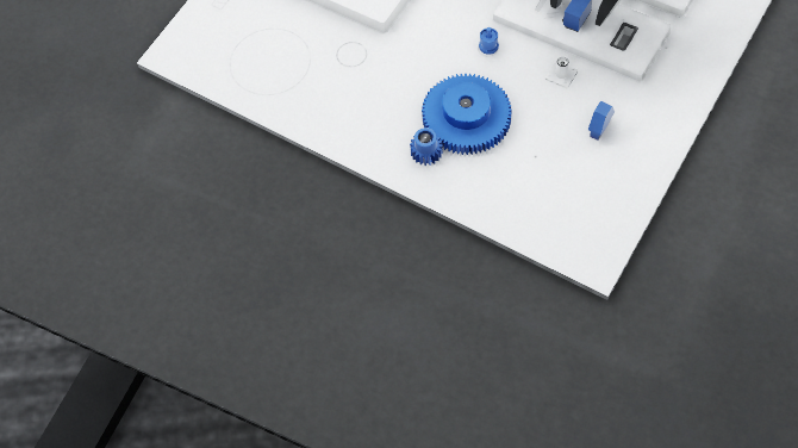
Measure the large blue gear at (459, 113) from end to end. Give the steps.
True size ≈ 6.2 cm
Edge pixels: (421, 113), (512, 113)
Size in the image = 512 - 421 = 91 px
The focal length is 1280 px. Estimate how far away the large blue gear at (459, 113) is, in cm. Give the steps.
Depth = focal length × true size / size in the image = 1280 × 6.2 / 91 = 87.2 cm
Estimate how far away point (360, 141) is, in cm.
90.9
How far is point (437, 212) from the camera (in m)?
0.869
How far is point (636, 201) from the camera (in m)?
0.852
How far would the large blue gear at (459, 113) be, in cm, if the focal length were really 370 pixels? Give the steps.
Depth = focal length × true size / size in the image = 370 × 6.2 / 91 = 25.2 cm
